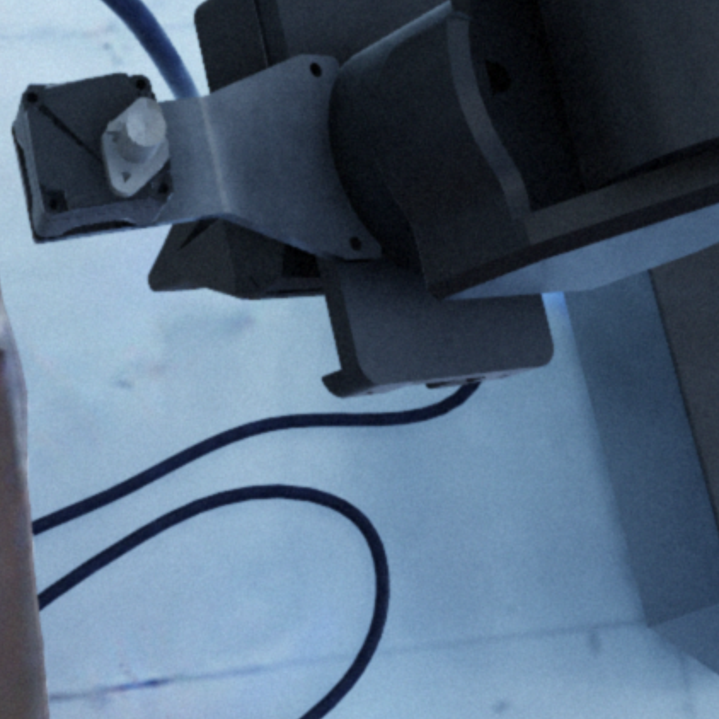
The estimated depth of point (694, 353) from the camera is 122.1 cm.
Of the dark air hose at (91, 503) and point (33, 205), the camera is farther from the dark air hose at (91, 503).
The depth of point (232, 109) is 33.2 cm.
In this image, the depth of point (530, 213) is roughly 31.1 cm.
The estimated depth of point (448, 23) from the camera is 31.6 cm.
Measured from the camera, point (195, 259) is 39.4 cm away.
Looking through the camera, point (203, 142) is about 32.5 cm away.
